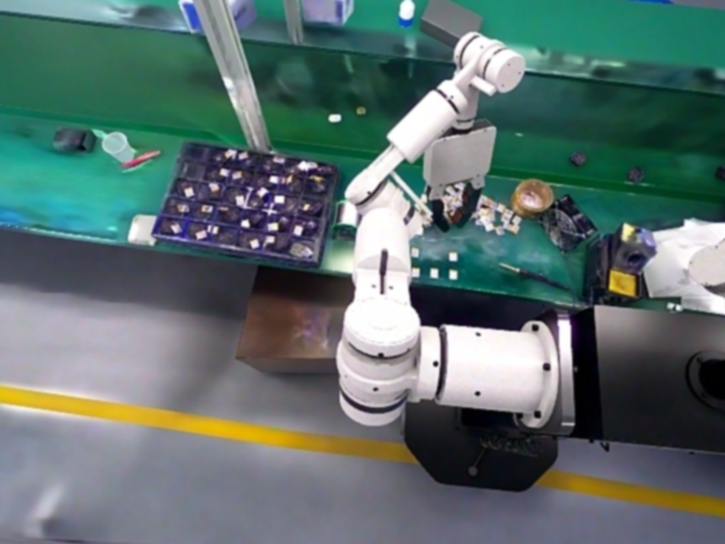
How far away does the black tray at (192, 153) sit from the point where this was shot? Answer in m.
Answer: 1.24
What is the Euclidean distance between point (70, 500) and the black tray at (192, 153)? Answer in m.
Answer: 1.40
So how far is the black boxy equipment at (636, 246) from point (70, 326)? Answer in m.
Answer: 2.06
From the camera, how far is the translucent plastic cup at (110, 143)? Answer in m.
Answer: 1.24
